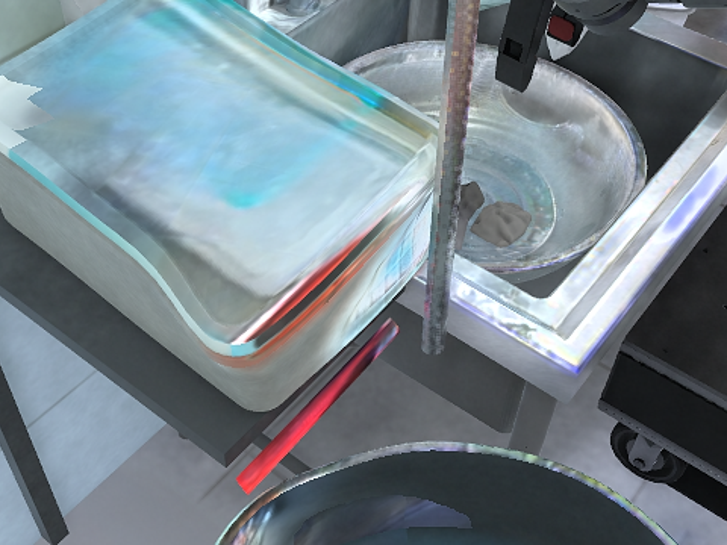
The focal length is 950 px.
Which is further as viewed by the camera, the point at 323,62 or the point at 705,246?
the point at 705,246

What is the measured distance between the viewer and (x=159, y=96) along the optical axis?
0.912 meters

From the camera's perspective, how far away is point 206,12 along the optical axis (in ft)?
3.316

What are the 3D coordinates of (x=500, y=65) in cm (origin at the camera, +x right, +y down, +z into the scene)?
(16.9, -25.6, 117.6)

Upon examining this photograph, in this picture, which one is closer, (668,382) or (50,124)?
(50,124)

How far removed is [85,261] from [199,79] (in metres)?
0.211

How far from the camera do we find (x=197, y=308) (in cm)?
73.8

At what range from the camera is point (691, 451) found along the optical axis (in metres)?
1.498

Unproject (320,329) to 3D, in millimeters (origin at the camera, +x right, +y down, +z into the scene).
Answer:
(-38, 50, 834)

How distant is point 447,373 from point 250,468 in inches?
15.01

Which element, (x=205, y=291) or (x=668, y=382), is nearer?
(x=205, y=291)

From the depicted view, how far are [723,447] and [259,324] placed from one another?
975 millimetres

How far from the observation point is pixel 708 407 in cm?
141.8

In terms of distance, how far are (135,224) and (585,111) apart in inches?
32.51

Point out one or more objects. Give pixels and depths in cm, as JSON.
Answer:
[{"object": "red rod", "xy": [365, 351], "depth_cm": 94.1}, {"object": "plastic box", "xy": [90, 250], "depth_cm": 86.5}]

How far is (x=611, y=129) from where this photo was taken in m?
1.362

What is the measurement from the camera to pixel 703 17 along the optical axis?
1789 millimetres

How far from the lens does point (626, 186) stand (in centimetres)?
128.1
